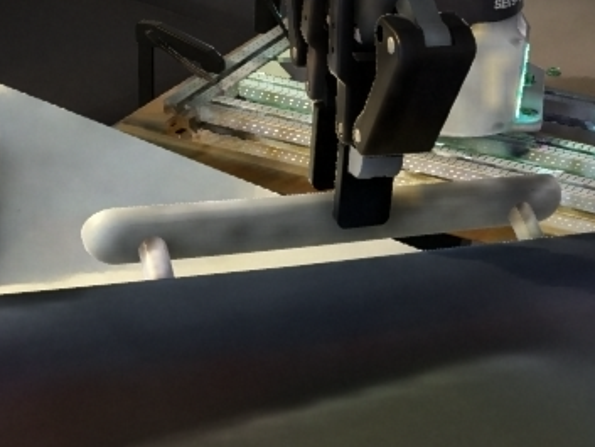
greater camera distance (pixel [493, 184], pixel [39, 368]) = pixel [493, 184]
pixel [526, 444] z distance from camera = 32.6 cm
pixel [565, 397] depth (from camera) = 34.8 cm
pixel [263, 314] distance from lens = 38.2 cm
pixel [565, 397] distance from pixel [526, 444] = 2.9 cm
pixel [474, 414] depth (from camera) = 33.8 cm
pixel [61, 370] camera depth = 34.7 cm
